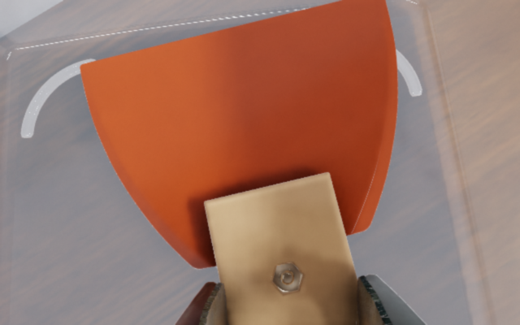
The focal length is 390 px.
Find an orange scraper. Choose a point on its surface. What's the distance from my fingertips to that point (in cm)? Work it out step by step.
Where the fingertips would meet: at (291, 297), depth ~ 9.8 cm
Orange scraper: at (277, 212), depth ~ 10.0 cm
Forward = object depth - fingertip depth = 10.0 - 9.8 = 0.2 cm
Right of the fingertips ~ -0.3 cm
Down from the fingertips ~ -2.1 cm
Total distance = sqrt(forward**2 + right**2 + down**2) = sqrt(0.2**2 + (-0.3)**2 + (-2.1)**2) = 2.1 cm
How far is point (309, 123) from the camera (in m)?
0.112
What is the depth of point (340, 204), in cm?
10.6
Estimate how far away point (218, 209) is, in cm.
10.1
